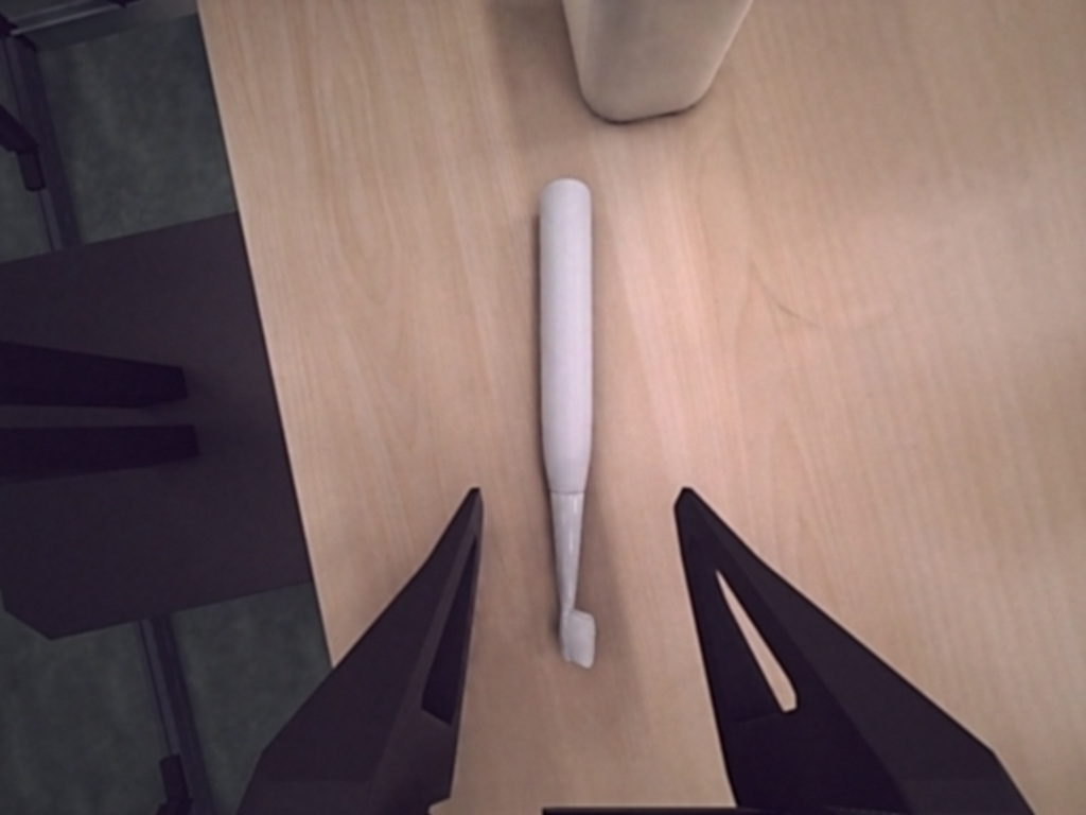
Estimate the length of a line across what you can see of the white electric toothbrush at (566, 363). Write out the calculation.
True size ~ 22.2 cm
Edge pixels: (564, 179), (570, 659)
Size in the image = sqrt((570 - 564)**2 + (659 - 179)**2) = 480 px
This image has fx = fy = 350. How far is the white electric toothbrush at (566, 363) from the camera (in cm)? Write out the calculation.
Distance from the camera = focal length * true size / size in the image = 350 * 22.2 / 480 = 16.2 cm
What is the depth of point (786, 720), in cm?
7.2
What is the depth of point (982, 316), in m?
0.185
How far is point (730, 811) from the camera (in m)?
0.080
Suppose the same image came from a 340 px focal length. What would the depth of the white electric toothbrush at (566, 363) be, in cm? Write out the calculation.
Distance from the camera = focal length * true size / size in the image = 340 * 22.2 / 480 = 15.7 cm
